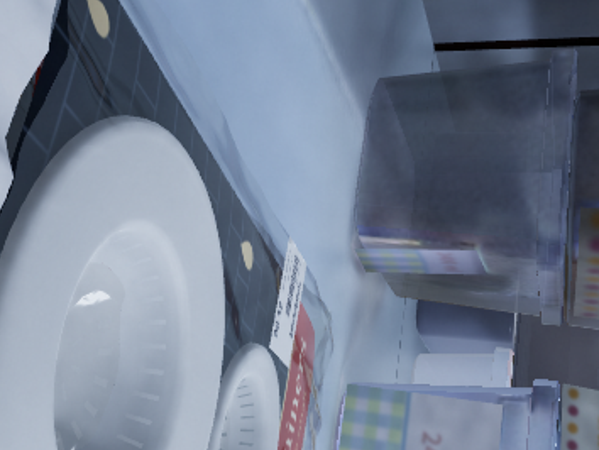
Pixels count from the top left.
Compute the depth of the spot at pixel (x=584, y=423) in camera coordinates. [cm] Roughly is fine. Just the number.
52
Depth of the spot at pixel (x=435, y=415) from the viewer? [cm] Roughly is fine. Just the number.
53
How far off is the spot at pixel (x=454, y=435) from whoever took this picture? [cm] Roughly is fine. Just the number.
52
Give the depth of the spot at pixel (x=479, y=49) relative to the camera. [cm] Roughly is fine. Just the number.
84
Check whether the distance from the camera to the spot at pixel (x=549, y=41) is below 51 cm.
No
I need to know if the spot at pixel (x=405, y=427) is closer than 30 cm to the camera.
No
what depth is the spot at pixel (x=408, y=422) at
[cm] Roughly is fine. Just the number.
53
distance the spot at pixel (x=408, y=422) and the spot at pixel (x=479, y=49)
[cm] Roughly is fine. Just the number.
44
